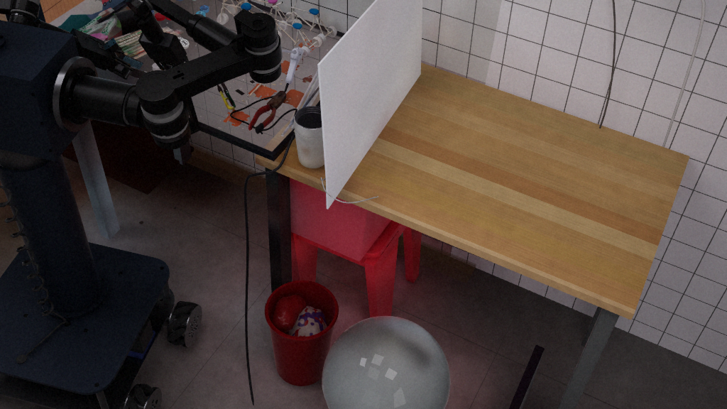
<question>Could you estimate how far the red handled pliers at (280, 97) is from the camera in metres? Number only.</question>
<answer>2.19</answer>
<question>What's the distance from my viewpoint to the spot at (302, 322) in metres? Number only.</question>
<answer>2.36</answer>
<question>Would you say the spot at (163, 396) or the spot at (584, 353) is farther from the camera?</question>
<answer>spot at (163, 396)</answer>
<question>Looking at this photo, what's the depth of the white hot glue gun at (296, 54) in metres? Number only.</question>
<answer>2.23</answer>
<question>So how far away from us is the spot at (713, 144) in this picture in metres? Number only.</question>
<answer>2.09</answer>
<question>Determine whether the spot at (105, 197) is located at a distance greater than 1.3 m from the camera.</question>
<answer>Yes.</answer>
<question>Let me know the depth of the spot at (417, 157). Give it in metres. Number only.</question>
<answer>2.09</answer>
